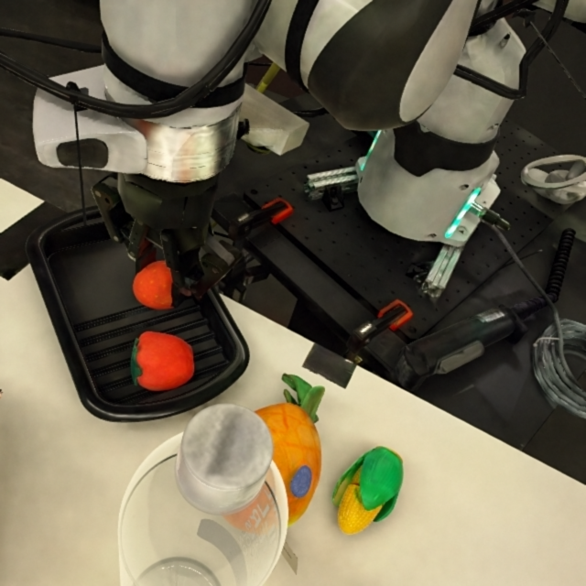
depth from camera for point (457, 317)

713 millimeters

Please determine how far apart the red toy fruit at (151, 293) and the grey cord at (512, 254) are.

489 millimeters

Less than 960 millimeters between the lens and the red toy fruit at (151, 293)?

yes

What distance is there between point (457, 317) and the toy corn cob at (369, 481)?

316 millimeters

How far are the red toy strawberry at (153, 356) and point (578, 358) from each other?

531 millimeters

Based on this photo, what's the distance between point (36, 301) and point (558, 232)?

740 millimeters

how far between point (309, 468) and point (225, 64)

285 millimeters

Looking at this photo, what's the depth of point (272, 115)?

435 millimeters

